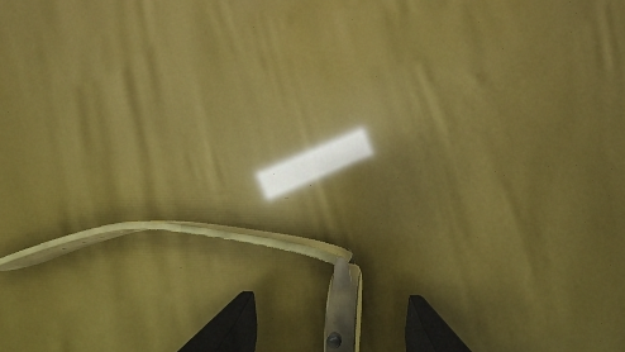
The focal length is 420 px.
The distance between the lens and the beige watch at pixel (x=346, y=317) is 10.4 cm.
The range from the camera to the point at (x=511, y=315) is 13.0 cm.
From where the picture was taken, the point at (x=530, y=218) is about 12.9 cm away.
The camera sees the point at (x=423, y=175) at a depth of 13.2 cm.
The depth of the point at (x=262, y=260) is 13.7 cm.
In terms of distance to the camera, between the point at (x=158, y=48) and the point at (x=314, y=246) the larger belongs to the point at (x=158, y=48).
